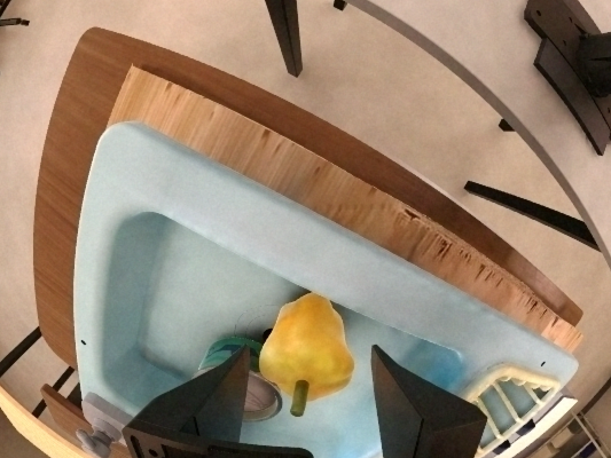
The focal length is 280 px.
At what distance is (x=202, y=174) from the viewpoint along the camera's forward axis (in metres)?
0.095

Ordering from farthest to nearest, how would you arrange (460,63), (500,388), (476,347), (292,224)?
1. (500,388)
2. (460,63)
3. (476,347)
4. (292,224)

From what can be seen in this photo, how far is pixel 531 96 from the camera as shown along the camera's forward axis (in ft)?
0.536

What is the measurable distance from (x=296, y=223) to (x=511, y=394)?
0.274 meters

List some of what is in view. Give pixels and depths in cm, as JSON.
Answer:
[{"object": "yellow bell pepper", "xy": [289, 362], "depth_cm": 12.3}, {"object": "yellow dish rack", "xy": [486, 377], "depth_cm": 12.3}]

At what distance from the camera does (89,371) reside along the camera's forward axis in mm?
137

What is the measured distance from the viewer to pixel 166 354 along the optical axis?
0.639 ft

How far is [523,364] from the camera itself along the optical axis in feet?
0.426

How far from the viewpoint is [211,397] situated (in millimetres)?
86

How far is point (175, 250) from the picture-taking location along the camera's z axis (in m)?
0.164

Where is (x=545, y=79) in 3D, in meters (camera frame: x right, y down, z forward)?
(0.219, -0.136, 0.156)

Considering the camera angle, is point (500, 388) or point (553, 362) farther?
point (500, 388)

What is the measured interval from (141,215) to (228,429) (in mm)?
109

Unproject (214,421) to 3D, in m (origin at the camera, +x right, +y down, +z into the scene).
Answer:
(-0.036, 0.075, 0.085)

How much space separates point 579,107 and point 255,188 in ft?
1.003

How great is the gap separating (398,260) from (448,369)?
101 mm

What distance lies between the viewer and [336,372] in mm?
123

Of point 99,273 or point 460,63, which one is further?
point 460,63
